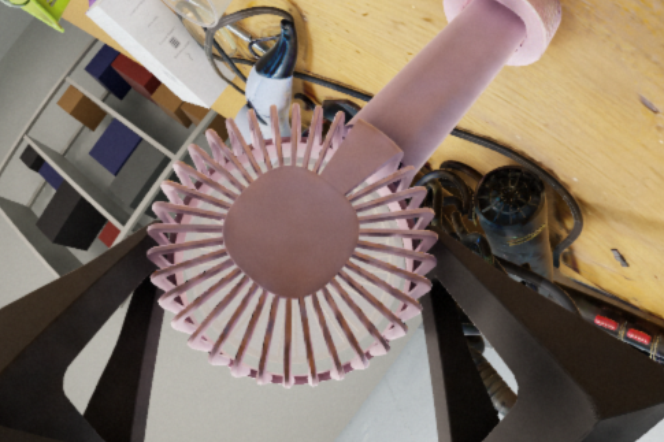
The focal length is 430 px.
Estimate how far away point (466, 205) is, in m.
0.28
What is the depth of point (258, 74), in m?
0.31
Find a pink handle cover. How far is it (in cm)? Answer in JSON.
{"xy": [414, 111], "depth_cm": 11.1}
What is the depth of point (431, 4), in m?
0.17
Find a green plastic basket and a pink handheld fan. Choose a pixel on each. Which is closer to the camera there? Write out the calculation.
Green plastic basket: at (45, 4), depth ~ 35.8 cm
Pink handheld fan: at (311, 216), depth ~ 9.3 cm
Comparison: 9.3 < 35.8
Closer to the camera: pink handheld fan
